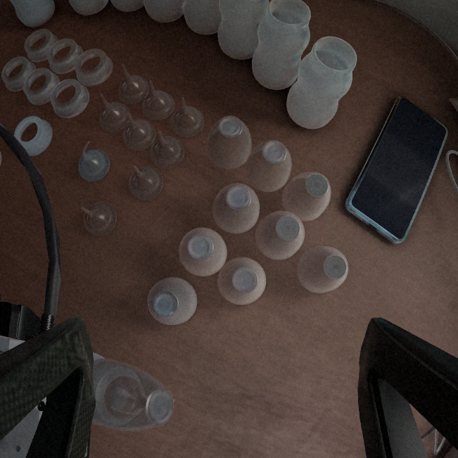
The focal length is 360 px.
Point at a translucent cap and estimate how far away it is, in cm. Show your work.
Position in the image: (313, 269)
Endpoints: (322, 246), (322, 292)
Span in the image = 292 - 246 = 46 px
Real span ≈ 4.2 cm
Distance = focal length * real span / span in the image = 360 * 4.2 / 46 = 32.9 cm
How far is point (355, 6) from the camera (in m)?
0.387
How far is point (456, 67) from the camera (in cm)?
37.7
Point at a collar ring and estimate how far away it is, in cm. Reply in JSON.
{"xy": [60, 63], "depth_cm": 35.2}
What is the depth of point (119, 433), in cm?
31.4
